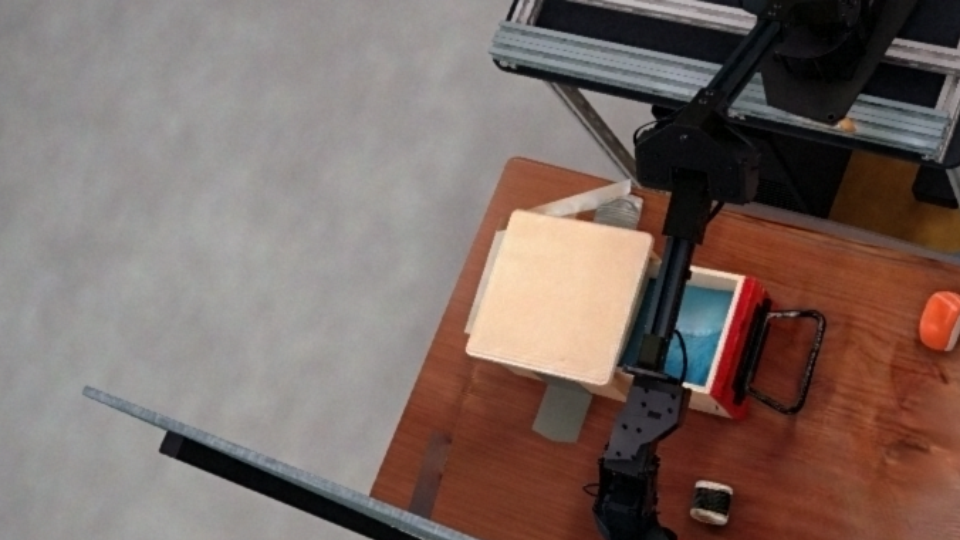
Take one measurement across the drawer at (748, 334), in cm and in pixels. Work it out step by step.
Actual size ≈ 13.2 cm
Opposite edges: (728, 417), (761, 285)
Size in pixels = √((761 − 728)² + (417 − 285)²) = 136 px
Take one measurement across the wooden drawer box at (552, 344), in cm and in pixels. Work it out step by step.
Actual size ≈ 22.5 cm
Opposite edges: (533, 430), (582, 220)
Size in pixels = √((582 − 533)² + (430 − 220)²) = 216 px
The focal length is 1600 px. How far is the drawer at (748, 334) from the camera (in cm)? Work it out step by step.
Depth = focal length × actual size / size in pixels = 1600 × 13.2 / 136 = 155.3 cm
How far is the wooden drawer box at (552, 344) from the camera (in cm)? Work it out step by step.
Depth = focal length × actual size / size in pixels = 1600 × 22.5 / 216 = 166.7 cm
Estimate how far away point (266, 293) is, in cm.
266.1
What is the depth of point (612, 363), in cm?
149.8
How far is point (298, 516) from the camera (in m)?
2.502
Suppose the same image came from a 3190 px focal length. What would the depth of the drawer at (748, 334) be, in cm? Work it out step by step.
Depth = focal length × actual size / size in pixels = 3190 × 13.2 / 136 = 309.6 cm
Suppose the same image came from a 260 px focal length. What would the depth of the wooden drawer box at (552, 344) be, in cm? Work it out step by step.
Depth = focal length × actual size / size in pixels = 260 × 22.5 / 216 = 27.1 cm
